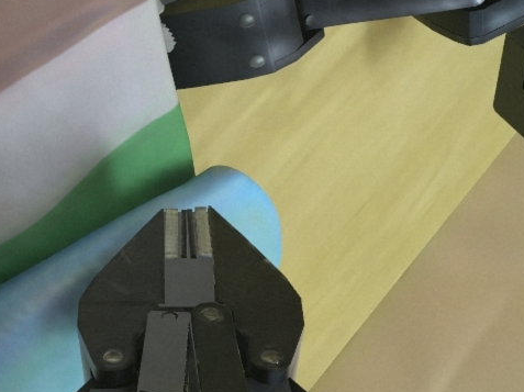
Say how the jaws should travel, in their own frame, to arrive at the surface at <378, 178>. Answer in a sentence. The TCP reaches the surface at <378, 178> after a tool-frame translation of 4.6 inches to the right, 4.0 inches down and 8.9 inches forward.
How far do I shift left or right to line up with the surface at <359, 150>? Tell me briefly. Should be 3.9 inches to the right.
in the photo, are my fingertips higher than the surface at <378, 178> No.
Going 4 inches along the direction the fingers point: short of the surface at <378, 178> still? yes
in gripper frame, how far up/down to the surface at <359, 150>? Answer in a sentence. The up/down offset of the surface at <359, 150> from the tool axis, in the end effector's frame, is 3.0 inches down.
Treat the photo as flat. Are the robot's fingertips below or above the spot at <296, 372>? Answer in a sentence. The robot's fingertips appear above the spot at <296, 372> in the photo.
